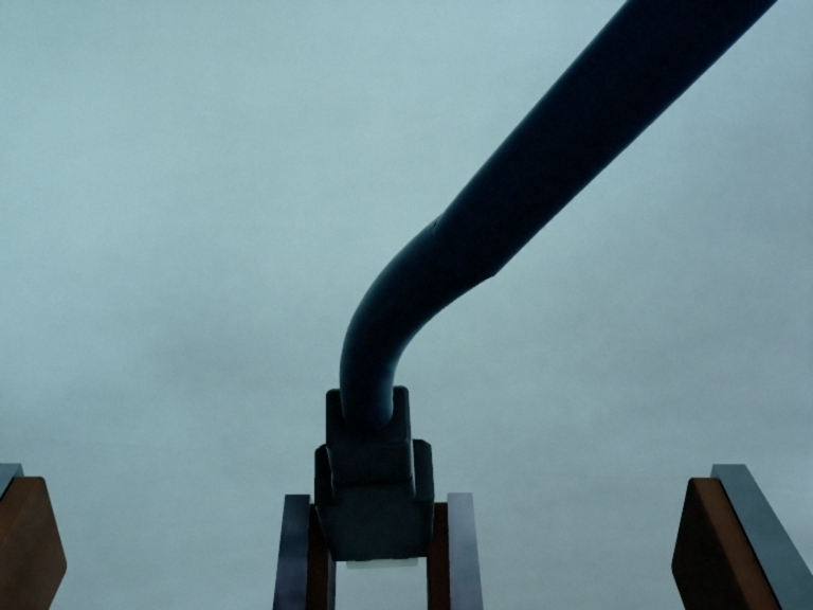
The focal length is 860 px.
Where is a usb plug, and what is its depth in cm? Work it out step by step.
Pixel: (355, 476)
Endpoints: (314, 480), (432, 474)
Apparent size = √((432 − 314)² + (480 − 474)²) = 118 px
Real size ≈ 1.5 cm
Depth = focal length × real size ÷ apparent size = 860 × 1.5 ÷ 118 = 10.9 cm
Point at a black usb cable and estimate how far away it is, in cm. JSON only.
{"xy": [426, 272], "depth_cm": 6.3}
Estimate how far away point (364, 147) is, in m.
0.25
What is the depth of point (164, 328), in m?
0.29
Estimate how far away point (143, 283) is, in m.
0.28
